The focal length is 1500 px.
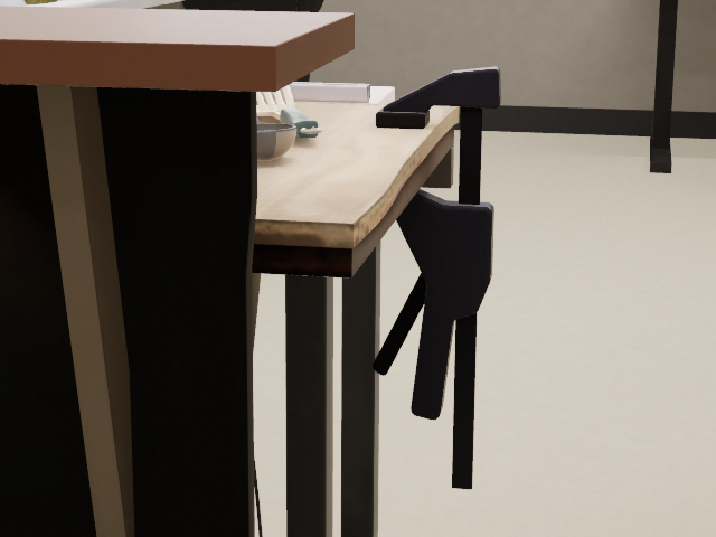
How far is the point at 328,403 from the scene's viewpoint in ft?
4.272

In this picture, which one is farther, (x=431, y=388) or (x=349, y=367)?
(x=349, y=367)

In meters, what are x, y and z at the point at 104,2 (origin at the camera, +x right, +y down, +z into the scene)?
(-0.153, -0.160, 0.905)

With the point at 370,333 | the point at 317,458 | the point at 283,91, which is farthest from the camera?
the point at 370,333

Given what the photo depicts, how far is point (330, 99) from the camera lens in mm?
1364

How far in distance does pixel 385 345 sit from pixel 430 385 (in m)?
0.041

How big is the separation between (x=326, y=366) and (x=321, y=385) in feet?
0.056

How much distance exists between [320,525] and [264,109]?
449mm

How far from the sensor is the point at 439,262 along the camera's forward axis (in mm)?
989

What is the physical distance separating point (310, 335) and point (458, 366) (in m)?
0.287

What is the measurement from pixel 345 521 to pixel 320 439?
0.346 meters

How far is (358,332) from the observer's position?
156.6 centimetres

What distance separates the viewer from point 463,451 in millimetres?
1026

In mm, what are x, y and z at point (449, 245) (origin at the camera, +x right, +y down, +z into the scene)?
(60, -15, 985)

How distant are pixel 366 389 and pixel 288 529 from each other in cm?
28.3

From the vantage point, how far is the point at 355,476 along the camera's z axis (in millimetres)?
1606

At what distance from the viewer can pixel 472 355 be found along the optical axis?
1.008m

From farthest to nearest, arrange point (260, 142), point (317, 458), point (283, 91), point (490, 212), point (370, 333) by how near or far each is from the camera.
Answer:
point (370, 333) > point (317, 458) > point (283, 91) > point (490, 212) > point (260, 142)

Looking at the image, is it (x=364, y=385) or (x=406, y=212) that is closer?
(x=406, y=212)

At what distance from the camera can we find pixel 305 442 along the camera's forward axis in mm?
1302

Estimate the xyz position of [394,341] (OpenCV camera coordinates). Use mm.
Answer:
(25, 49, 1012)

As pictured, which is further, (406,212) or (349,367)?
(349,367)

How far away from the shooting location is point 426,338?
1.003 metres
